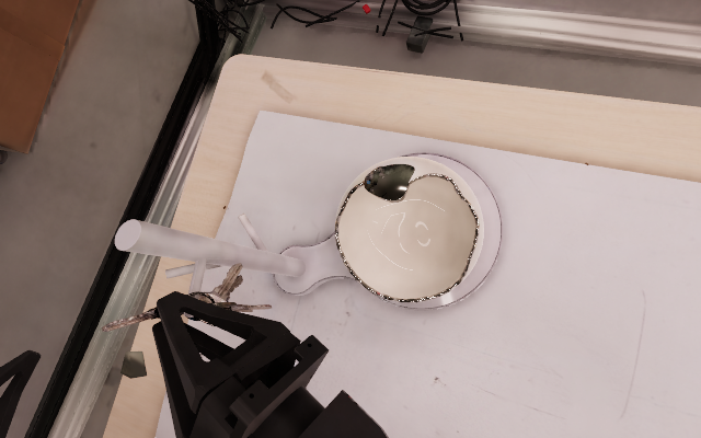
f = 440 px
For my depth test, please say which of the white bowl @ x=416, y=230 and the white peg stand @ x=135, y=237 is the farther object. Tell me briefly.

The farther one is the white bowl.

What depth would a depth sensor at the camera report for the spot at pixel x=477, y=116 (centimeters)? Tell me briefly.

Around 49.8 centimeters.

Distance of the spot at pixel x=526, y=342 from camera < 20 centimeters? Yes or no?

No.

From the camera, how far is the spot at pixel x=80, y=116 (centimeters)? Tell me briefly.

Looks like 147.3 centimeters.

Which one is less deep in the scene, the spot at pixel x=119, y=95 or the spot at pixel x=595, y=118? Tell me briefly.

The spot at pixel x=595, y=118 is closer.

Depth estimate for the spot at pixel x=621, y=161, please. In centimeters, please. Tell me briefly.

I'd estimate 44.6 centimeters.

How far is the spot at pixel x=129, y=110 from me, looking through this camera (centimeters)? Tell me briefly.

Maybe 141.6 centimeters.

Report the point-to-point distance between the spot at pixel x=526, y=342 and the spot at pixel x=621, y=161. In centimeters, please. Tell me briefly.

roughly 20.8 centimeters

